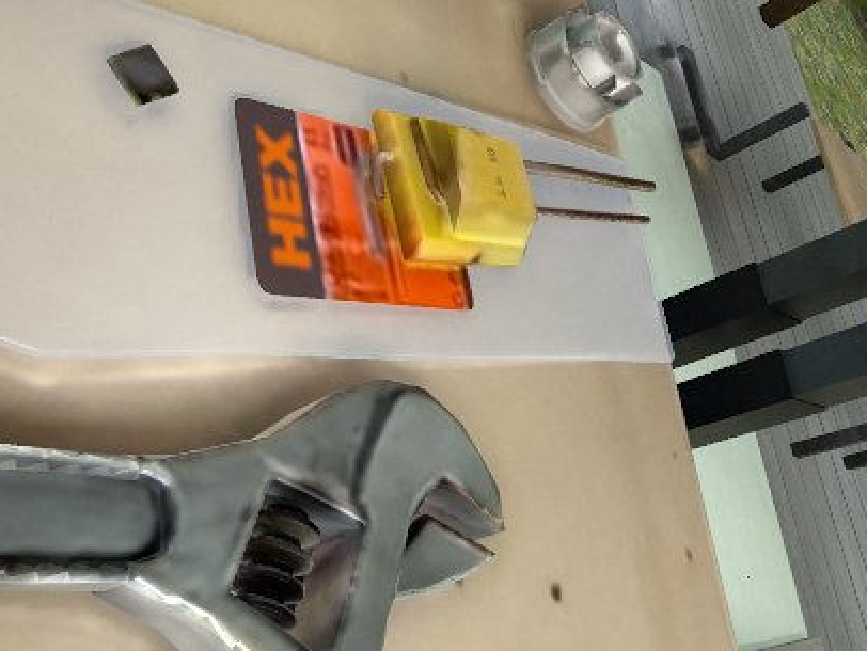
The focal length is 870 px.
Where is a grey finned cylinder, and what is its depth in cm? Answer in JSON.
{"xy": [592, 84], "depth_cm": 36.3}
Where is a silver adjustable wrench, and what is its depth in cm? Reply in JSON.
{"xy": [176, 541], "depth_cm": 16.1}
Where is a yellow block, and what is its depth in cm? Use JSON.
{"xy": [475, 220], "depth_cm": 26.7}
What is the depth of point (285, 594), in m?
0.174
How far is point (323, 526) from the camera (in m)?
0.192
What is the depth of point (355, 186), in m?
0.252
